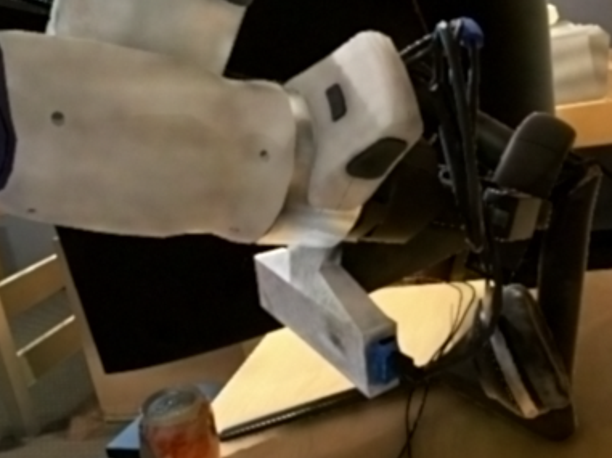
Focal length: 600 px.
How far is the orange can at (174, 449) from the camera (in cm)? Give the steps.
Actual size ≈ 7.1 cm
Edges: (141, 456), (219, 440)
Size in the image = √((219 − 141)² + (456 − 440)²) = 80 px
Distance from the camera = focal length × actual size ÷ size in the image = 600 × 7.1 ÷ 80 = 53.2 cm
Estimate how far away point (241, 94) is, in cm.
29.4
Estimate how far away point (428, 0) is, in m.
0.69
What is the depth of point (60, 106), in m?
0.23
